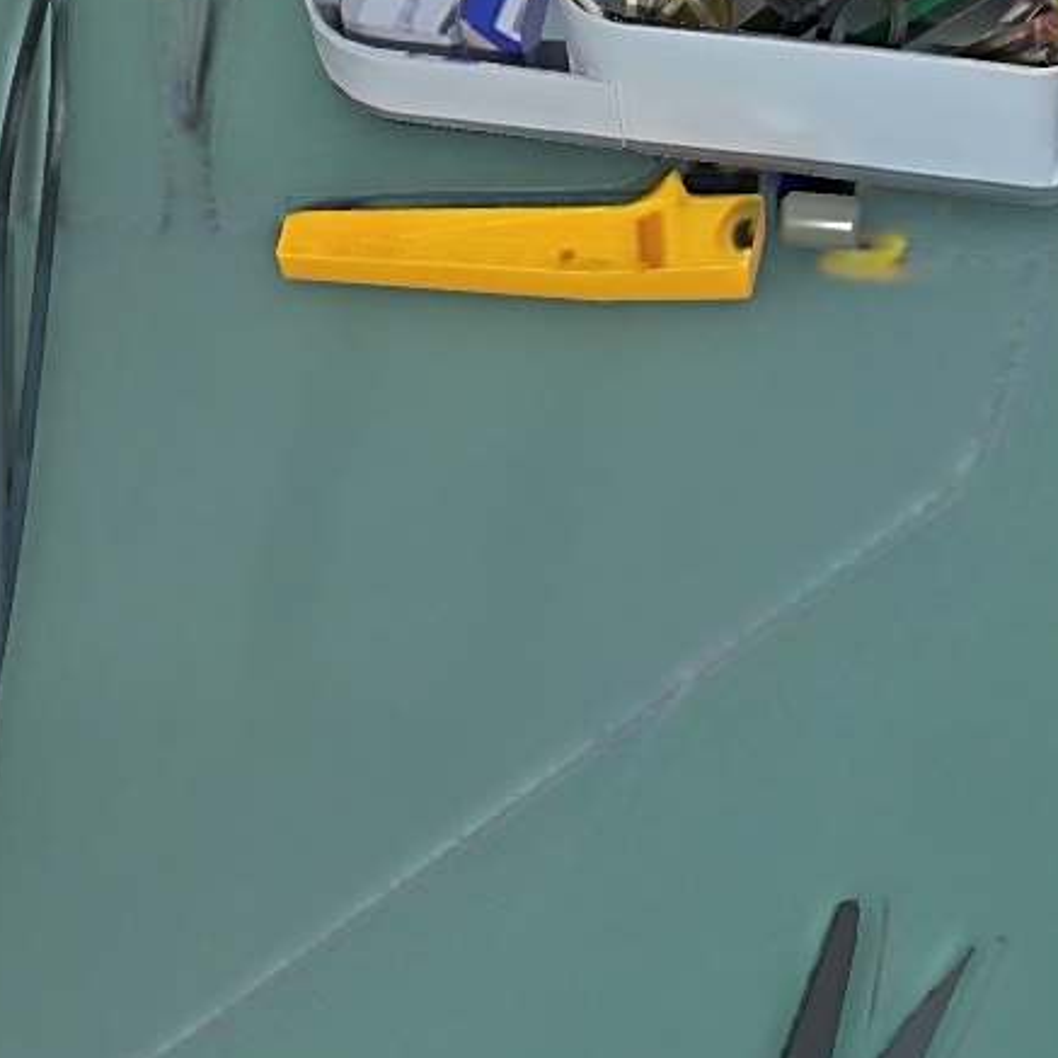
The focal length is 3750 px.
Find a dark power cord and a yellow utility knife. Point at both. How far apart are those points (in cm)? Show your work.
Dark power cord: pixel (13, 531), depth ≈ 107.9 cm
Yellow utility knife: pixel (693, 262), depth ≈ 112.3 cm
Gap across the image ≈ 20.9 cm
Depth gap = 112.3 − 107.9 = 4.4 cm
Straight-line distance = √(gap across the image² + depth gap²) = √(20.9² + 4.4²) = 21.4 cm
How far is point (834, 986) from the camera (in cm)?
104.1
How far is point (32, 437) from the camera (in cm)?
109.2
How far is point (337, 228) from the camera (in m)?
1.133
